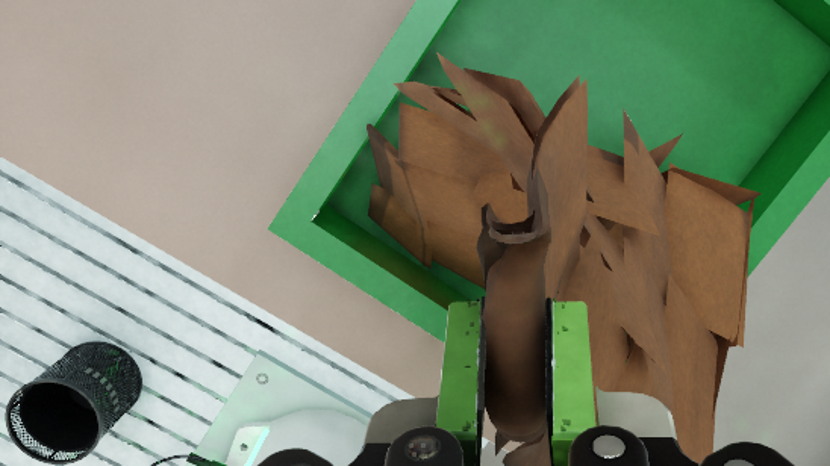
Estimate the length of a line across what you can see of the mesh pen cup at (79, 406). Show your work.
True span ~ 7.9 cm
Opposite edges: (44, 370), (105, 432)
Apparent span = sqrt((105 - 44)**2 + (432 - 370)**2) = 87 px
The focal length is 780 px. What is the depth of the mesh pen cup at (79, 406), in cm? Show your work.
Distance from the camera = focal length * true span / apparent span = 780 * 7.9 / 87 = 70.8 cm
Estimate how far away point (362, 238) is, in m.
0.592
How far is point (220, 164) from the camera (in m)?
0.603
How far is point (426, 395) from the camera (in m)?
0.663
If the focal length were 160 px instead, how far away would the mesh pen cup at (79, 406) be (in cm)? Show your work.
Distance from the camera = focal length * true span / apparent span = 160 * 7.9 / 87 = 14.5 cm
